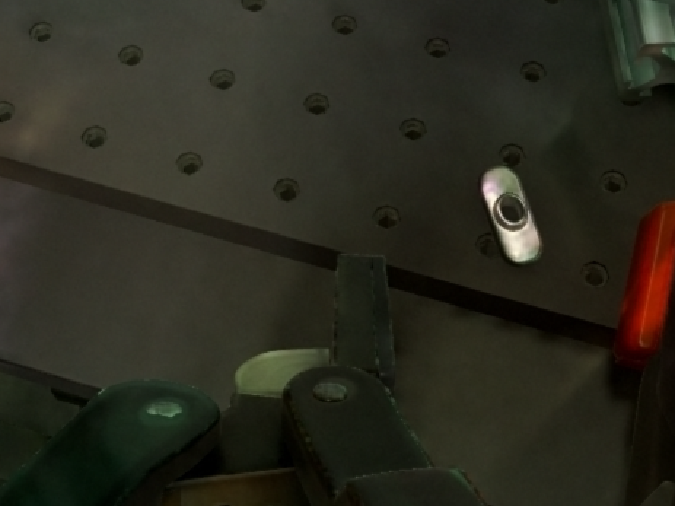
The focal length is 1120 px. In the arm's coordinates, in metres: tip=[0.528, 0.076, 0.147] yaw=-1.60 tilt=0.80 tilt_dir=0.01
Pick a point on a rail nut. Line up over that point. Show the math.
Rail nut: pixel (496, 180)
Where the gripper would land: (456, 463)
Gap right in the picture: about 0.009 m
Gap up in the picture: about 0.065 m
Picture right, in the arm's axes = (cos(yaw), sin(yaw)) = (cos(-1.60), sin(-1.60)) = (-0.029, -1.000)
Picture up, in the arm's axes = (-sin(yaw), cos(yaw)) = (1.000, -0.029)
Move = gap right * picture right + gap up * picture up = 0.009 * (-0.029, -1.000) + 0.065 * (1.000, -0.029) = (0.065, -0.011) m
New position = tip + move = (0.528, 0.076) + (0.065, -0.011) = (0.593, 0.065) m
Length of the move = sqrt(0.065^2 + (-0.011)^2) = 0.066 m
Lined up already (within 0.02 m)? 0.066 >= 0.02, so no
